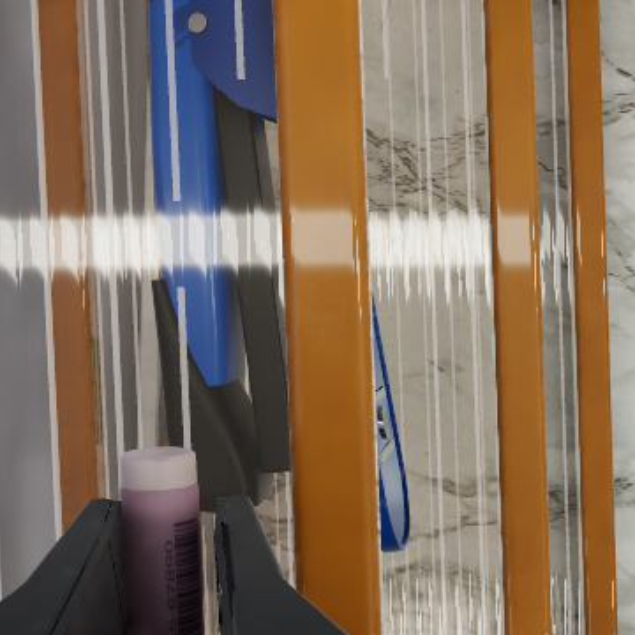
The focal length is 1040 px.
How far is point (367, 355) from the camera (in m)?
0.148
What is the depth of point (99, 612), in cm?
11.5
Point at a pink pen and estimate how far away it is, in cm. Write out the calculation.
Location: (170, 582)
Edge pixels: (123, 543), (200, 539)
Size in the image = √((200 − 123)² + (543 − 539)²) = 77 px
Real size ≈ 1.0 cm
Distance = focal length × real size / size in the image = 1040 × 1.0 / 77 = 13.5 cm
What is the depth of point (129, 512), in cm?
14.0
